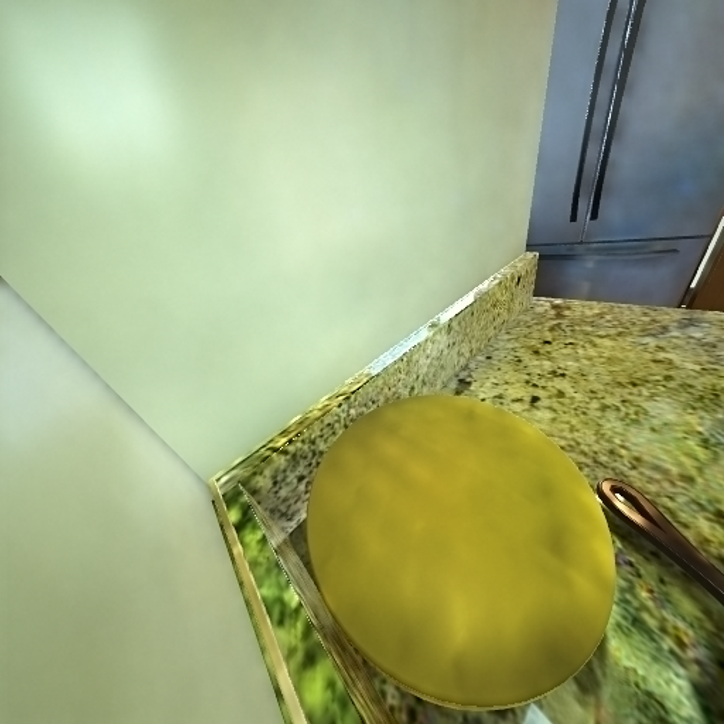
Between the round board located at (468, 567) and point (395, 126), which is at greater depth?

point (395, 126)

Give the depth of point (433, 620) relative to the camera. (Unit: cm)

12.5

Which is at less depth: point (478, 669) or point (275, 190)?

point (478, 669)

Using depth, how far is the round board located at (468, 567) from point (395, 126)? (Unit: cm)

34.1

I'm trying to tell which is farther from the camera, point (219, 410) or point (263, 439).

point (263, 439)

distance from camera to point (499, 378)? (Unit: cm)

37.2

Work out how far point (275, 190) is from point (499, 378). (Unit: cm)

36.0

